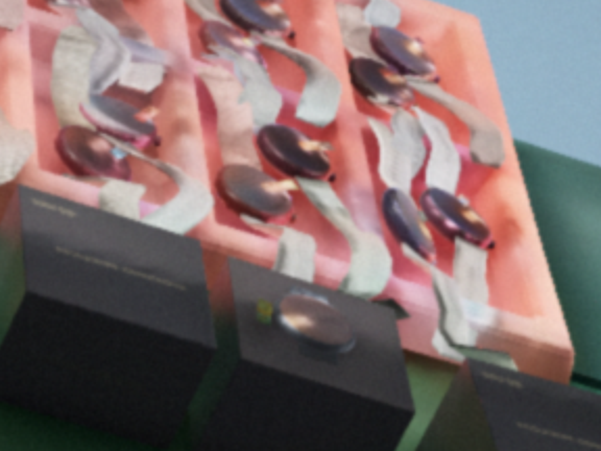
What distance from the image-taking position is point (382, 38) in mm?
2003

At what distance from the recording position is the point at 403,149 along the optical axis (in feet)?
6.169

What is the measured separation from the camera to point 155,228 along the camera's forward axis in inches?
63.97

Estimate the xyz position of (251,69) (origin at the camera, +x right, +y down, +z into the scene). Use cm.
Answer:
(-2.7, -8.7, 187.1)

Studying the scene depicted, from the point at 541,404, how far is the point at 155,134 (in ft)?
0.921

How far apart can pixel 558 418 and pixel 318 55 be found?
384 millimetres

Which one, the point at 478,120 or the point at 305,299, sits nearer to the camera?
the point at 305,299

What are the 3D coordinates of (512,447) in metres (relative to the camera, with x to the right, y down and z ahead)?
(0.100, 0.105, 1.592)

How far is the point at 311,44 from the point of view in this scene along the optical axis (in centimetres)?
196.3

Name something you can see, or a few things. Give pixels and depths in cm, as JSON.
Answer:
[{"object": "dark grey lid", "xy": [543, 449], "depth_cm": 160.3}]

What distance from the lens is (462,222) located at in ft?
6.048

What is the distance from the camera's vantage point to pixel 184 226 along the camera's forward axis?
66.52 inches

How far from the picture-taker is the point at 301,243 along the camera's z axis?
1.726m

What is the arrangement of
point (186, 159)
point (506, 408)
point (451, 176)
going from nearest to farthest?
point (506, 408)
point (186, 159)
point (451, 176)

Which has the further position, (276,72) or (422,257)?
(276,72)

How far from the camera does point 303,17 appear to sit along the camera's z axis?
78.59 inches

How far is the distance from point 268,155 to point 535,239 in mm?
160

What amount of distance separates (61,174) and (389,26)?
0.372 meters
